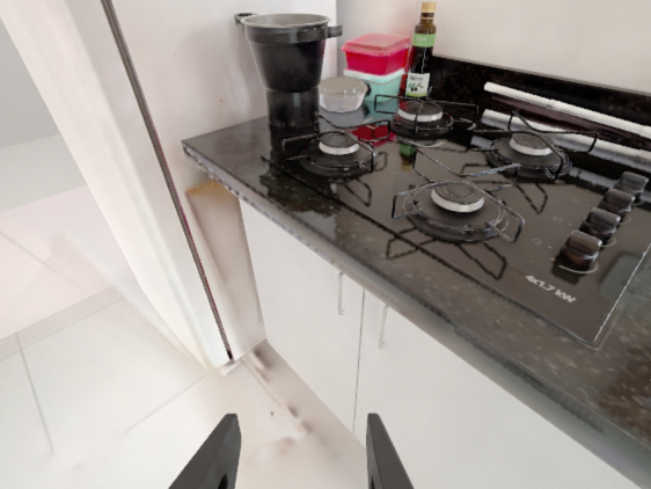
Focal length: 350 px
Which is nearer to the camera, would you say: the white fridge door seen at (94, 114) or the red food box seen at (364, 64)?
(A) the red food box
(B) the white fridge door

B

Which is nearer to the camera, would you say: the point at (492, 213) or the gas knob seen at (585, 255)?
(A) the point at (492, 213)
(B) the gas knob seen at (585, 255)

B

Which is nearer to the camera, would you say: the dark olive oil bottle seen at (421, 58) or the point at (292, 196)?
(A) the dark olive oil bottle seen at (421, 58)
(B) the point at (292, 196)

B

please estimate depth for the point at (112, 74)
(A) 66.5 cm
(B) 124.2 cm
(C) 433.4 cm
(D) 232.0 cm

A

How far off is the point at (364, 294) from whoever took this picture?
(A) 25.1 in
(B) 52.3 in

A

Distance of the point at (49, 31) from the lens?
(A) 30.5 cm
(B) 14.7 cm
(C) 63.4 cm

C

